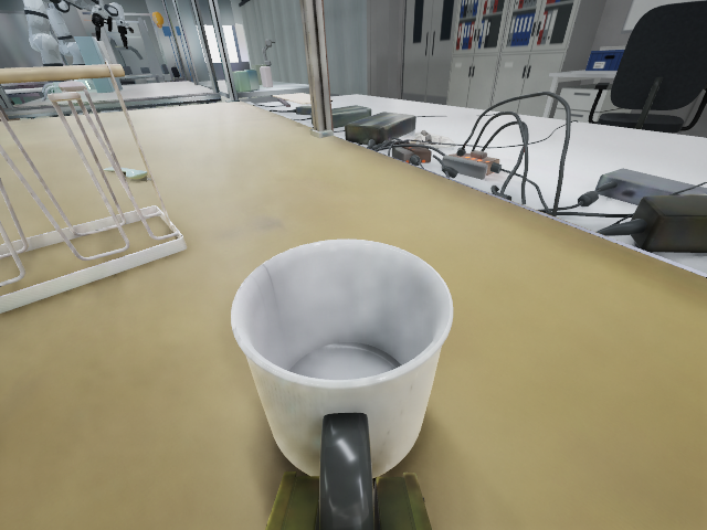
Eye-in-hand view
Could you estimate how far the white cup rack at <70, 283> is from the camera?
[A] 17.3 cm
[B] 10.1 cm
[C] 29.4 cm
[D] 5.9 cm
[C] 29.4 cm
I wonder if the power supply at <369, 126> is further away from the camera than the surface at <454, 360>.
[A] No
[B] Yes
[B] Yes
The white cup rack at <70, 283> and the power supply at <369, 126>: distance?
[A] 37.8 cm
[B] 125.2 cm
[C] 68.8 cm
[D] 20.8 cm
[C] 68.8 cm
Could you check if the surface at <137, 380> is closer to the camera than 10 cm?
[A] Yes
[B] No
[B] No
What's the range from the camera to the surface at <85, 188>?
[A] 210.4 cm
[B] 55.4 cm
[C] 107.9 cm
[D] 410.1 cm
[B] 55.4 cm
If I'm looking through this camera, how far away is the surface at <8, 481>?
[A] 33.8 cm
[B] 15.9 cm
[B] 15.9 cm
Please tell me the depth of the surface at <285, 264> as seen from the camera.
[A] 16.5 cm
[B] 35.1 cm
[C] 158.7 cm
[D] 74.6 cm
[A] 16.5 cm
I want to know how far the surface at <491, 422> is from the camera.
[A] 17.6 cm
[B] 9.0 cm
[A] 17.6 cm
